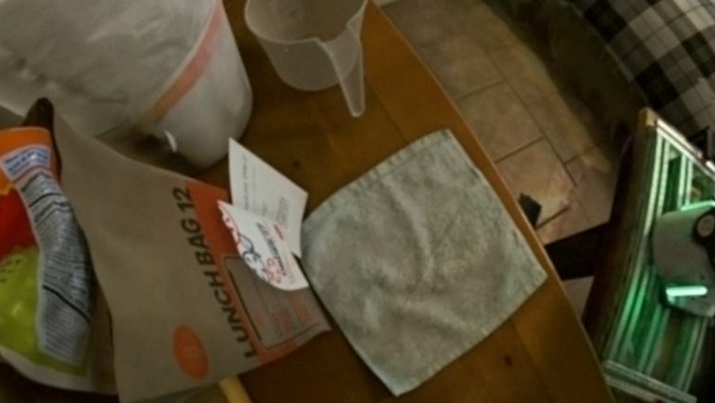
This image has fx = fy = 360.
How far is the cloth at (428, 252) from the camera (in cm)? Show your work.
Real size ≈ 23.2 cm
Edge pixels: (334, 318), (501, 202)
Size in the image = √((501 − 334)² + (318 − 202)²) = 203 px
Depth = focal length × real size / size in the image = 360 × 23.2 / 203 = 41.1 cm
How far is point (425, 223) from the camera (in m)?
0.396
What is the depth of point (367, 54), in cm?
42.5
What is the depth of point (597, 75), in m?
1.221
